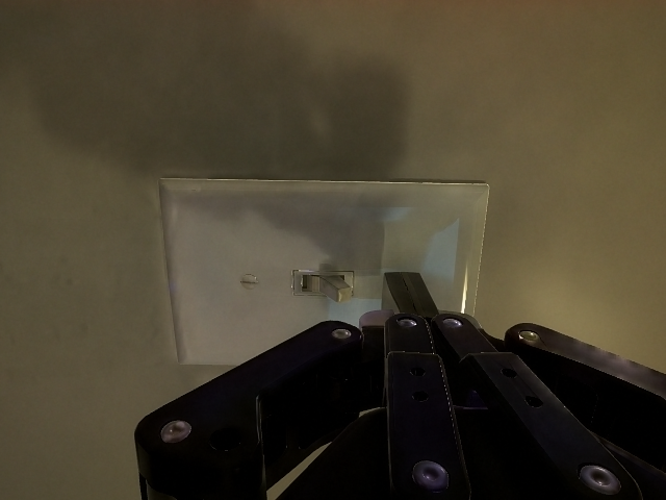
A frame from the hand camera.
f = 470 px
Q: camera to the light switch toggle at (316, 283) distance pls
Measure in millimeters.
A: I'd estimate 190 millimeters.
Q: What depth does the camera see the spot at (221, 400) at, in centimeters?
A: 9.2 centimeters.
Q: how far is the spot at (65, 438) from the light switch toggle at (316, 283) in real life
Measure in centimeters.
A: It's about 14.5 centimeters.
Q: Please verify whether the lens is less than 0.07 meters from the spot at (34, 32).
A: No.
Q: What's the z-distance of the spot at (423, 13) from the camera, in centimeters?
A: About 16.5 centimeters.
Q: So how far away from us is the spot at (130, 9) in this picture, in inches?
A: About 6.5 inches from the camera.
